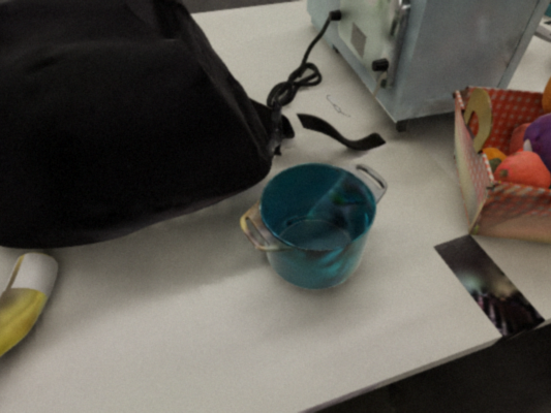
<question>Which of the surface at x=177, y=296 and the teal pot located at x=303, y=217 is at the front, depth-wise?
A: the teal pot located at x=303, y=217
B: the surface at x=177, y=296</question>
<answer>B</answer>
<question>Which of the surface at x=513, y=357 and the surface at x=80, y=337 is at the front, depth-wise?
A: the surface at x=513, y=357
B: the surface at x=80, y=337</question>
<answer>B</answer>
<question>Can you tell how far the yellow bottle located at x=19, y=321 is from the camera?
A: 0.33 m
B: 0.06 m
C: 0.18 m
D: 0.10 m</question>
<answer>A</answer>
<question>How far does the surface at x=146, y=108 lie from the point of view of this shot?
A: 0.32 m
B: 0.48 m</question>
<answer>A</answer>
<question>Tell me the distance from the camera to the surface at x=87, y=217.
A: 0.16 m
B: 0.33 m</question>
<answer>B</answer>
